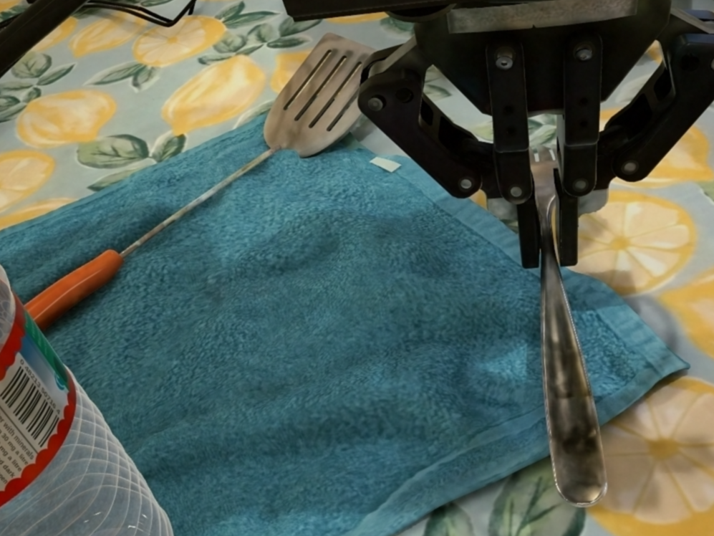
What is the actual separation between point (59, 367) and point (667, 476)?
0.213 m

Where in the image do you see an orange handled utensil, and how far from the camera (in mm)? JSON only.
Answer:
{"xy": [106, 268], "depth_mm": 424}

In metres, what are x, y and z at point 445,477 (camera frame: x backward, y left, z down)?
(-0.302, -0.034, 0.079)

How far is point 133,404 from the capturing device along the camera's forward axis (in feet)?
1.191

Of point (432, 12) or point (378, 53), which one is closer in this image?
point (432, 12)

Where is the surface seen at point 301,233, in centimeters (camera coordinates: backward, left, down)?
(-41.7, 2.9, -1.8)

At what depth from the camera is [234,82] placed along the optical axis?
1.893 ft

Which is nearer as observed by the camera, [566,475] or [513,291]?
[566,475]

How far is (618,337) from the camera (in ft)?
1.096

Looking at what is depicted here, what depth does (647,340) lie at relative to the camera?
33.0 cm

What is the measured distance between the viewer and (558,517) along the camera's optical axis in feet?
0.944

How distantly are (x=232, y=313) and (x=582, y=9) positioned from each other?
21.5cm

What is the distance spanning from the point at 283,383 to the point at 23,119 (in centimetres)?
35.6

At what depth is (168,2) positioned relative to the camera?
70.7 centimetres

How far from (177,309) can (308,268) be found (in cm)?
6.8

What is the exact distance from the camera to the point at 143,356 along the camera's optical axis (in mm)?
384

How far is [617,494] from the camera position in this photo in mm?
290

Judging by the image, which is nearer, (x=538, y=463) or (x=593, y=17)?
(x=593, y=17)
